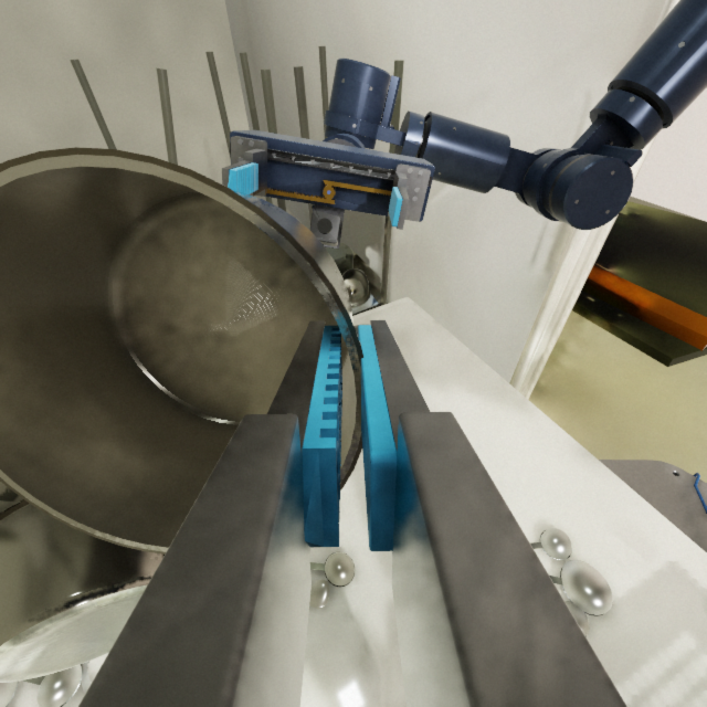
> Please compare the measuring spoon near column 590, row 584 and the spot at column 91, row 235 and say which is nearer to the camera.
spot at column 91, row 235
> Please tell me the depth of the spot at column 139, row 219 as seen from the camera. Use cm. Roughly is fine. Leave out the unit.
10
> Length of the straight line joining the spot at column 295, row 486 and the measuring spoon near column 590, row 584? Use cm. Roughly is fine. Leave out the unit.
37
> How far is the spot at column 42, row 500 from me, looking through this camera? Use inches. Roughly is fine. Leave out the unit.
3
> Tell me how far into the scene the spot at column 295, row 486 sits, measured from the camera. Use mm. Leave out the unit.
36
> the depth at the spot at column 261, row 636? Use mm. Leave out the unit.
22
